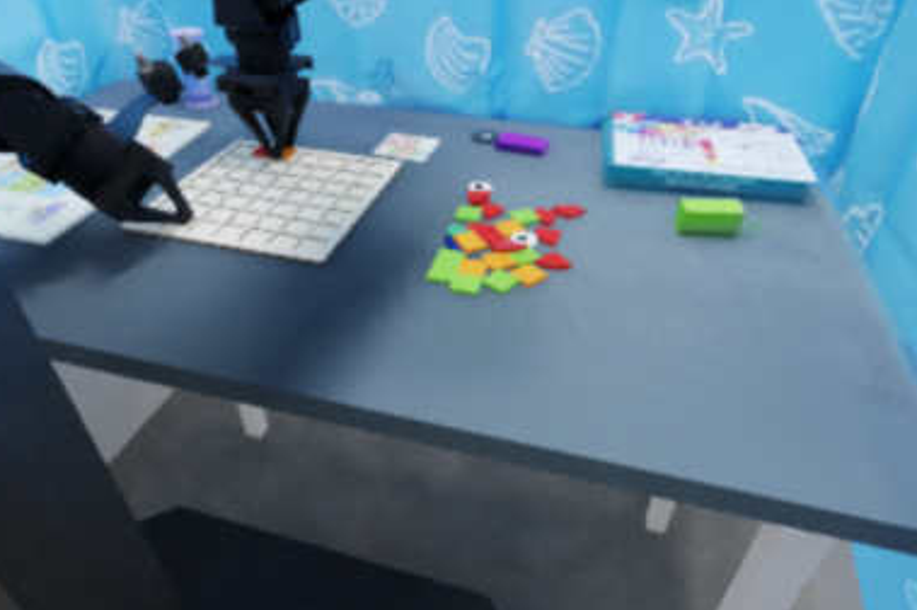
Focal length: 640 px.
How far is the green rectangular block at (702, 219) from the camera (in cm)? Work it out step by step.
Real size ≈ 6.5 cm
Edges: (675, 219), (742, 219)
Size in pixels = 742 - 675 = 67 px
Depth = focal length * real size / size in pixels = 640 * 6.5 / 67 = 62.1 cm
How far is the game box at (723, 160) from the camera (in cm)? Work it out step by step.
Real size ≈ 22.8 cm
Edges: (602, 150), (809, 168)
Size in pixels = sqrt((809 - 602)^2 + (168 - 150)^2) = 208 px
Depth = focal length * real size / size in pixels = 640 * 22.8 / 208 = 70.2 cm
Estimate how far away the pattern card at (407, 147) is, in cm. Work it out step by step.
Real size ≈ 7.0 cm
Edges: (379, 144), (432, 151)
Size in pixels = sqrt((432 - 379)^2 + (151 - 144)^2) = 53 px
Depth = focal length * real size / size in pixels = 640 * 7.0 / 53 = 84.5 cm
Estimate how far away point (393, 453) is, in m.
1.36
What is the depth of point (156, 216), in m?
0.60
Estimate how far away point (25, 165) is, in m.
0.51
